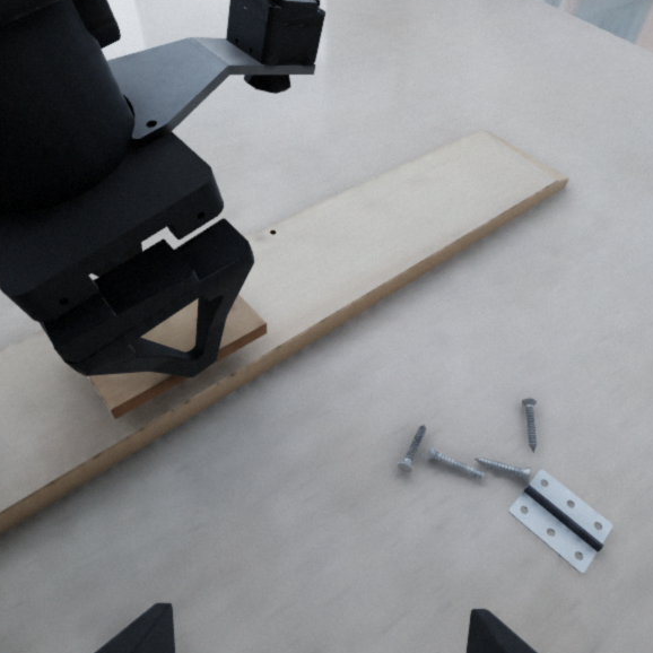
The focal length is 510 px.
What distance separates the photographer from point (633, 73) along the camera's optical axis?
55.3 cm

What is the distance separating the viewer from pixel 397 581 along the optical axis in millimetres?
211

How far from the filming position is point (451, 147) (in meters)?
0.405

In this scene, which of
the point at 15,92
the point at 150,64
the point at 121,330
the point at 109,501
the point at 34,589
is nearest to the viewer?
the point at 15,92

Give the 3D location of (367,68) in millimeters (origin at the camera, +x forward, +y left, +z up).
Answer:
(516, -41, 258)

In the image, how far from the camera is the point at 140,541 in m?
0.215

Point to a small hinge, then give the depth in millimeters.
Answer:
[582, 529], 225 millimeters

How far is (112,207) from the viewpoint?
0.146 meters

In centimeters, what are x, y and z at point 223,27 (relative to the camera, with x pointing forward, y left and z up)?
(55.4, 11.0, 31.9)

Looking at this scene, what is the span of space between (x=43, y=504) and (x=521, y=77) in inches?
21.87

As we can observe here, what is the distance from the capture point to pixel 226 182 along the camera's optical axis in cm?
37.9

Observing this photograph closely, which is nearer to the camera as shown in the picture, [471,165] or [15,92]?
[15,92]

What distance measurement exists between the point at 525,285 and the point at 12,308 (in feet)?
1.010

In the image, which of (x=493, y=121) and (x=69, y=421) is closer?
(x=69, y=421)

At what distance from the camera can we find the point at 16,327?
0.282m

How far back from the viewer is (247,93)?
467mm

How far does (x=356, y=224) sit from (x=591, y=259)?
6.49 inches

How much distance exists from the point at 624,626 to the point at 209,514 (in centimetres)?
17.8
